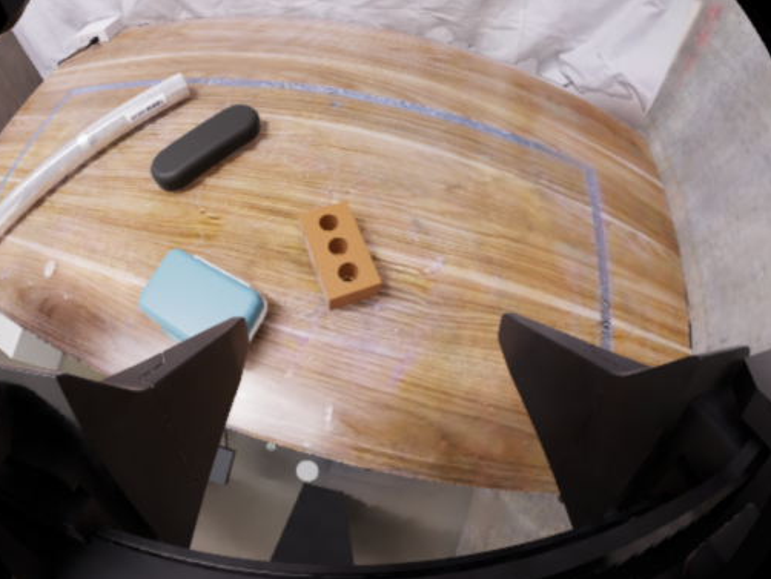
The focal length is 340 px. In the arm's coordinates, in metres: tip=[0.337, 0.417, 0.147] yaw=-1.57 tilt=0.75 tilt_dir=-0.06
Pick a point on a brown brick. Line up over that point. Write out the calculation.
Brown brick: pixel (320, 234)
Going straight down, the gripper lands at: (348, 384)
Offset right in the image ≈ -0.029 m
Offset up in the image ≈ 0.141 m
Image right, in the arm's axes = (cos(yaw), sin(yaw)) = (cos(-1.57), sin(-1.57)) = (0.001, -1.000)
Image up, in the arm's axes = (-sin(yaw), cos(yaw)) = (1.000, 0.001)
Move = offset right · image right + offset up · image up = -0.029 · (0.001, -1.000) + 0.141 · (1.000, 0.001) = (0.141, 0.029) m
Target = tip + move = (0.337, 0.417) + (0.141, 0.029) = (0.478, 0.446) m
Length of the move = √(0.141² + 0.029²) = 0.144 m
Already lined up (within 0.02 m)? 0.144 ≥ 0.02, so no
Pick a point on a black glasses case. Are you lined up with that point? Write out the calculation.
Black glasses case: pixel (166, 172)
Going straight down, the gripper lands at: (348, 384)
Offset right in the image ≈ -0.220 m
Offset up in the image ≈ 0.234 m
Image right, in the arm's axes = (cos(yaw), sin(yaw)) = (cos(-1.57), sin(-1.57)) = (0.001, -1.000)
Image up, in the arm's axes = (-sin(yaw), cos(yaw)) = (1.000, 0.001)
Move = offset right · image right + offset up · image up = -0.220 · (0.001, -1.000) + 0.234 · (1.000, 0.001) = (0.234, 0.220) m
Target = tip + move = (0.337, 0.417) + (0.234, 0.220) = (0.571, 0.637) m
Length of the move = √(0.234² + 0.220²) = 0.321 m
Lined up (within 0.02 m)? 0.321 ≥ 0.02, so no
